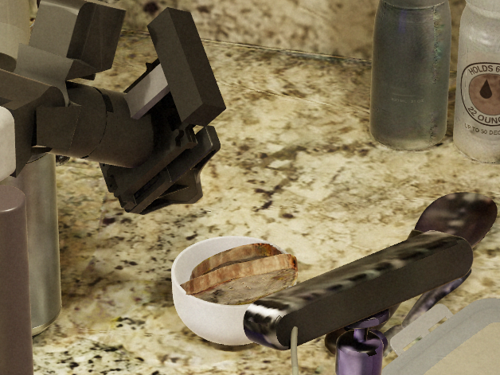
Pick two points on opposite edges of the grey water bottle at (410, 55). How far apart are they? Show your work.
True size ≈ 7.2 cm
Edge pixels: (371, 54), (450, 57)
Apparent size = √((450 − 371)² + (57 − 54)²) = 79 px
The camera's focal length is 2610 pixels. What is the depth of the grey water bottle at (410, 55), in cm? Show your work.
Distance = focal length × true size ÷ apparent size = 2610 × 7.2 ÷ 79 = 237.9 cm
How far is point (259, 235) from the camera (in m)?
2.36
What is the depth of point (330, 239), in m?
2.35
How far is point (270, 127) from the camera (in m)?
2.52
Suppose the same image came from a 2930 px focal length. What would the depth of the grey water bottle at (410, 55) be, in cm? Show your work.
Distance = focal length × true size ÷ apparent size = 2930 × 7.2 ÷ 79 = 267.0 cm
